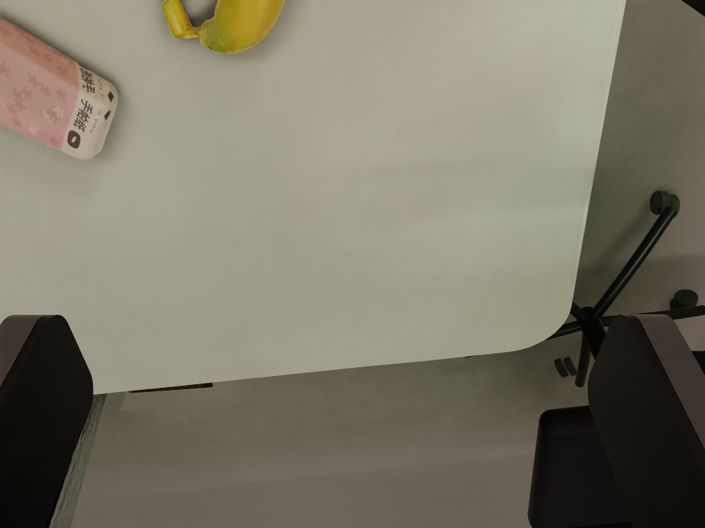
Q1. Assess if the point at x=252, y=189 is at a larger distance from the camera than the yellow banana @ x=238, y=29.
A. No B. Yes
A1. B

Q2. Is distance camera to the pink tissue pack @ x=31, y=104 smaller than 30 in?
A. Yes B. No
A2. A

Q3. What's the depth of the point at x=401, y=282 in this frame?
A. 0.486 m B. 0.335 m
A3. A

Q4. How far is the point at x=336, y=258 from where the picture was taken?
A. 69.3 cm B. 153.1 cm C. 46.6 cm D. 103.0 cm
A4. C

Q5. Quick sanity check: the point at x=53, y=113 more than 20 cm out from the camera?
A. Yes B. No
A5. A

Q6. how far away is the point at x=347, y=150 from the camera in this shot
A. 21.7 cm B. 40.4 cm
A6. B

